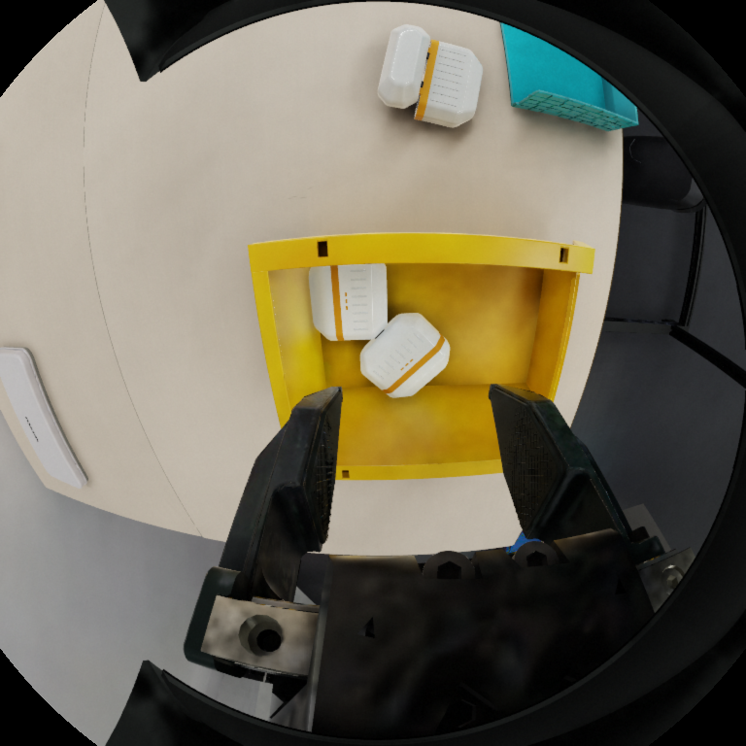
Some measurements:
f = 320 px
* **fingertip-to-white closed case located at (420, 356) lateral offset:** Right by 0.4 inches
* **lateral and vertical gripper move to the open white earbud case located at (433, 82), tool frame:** Right by 0.5 inches, then up by 5.1 inches
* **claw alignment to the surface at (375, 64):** Left by 0.7 inches, then up by 5.8 inches
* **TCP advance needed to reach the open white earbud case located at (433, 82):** 3.4 inches
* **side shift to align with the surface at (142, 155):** Left by 7.0 inches
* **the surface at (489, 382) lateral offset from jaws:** Right by 2.5 inches
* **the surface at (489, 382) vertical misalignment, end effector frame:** Down by 2.3 inches
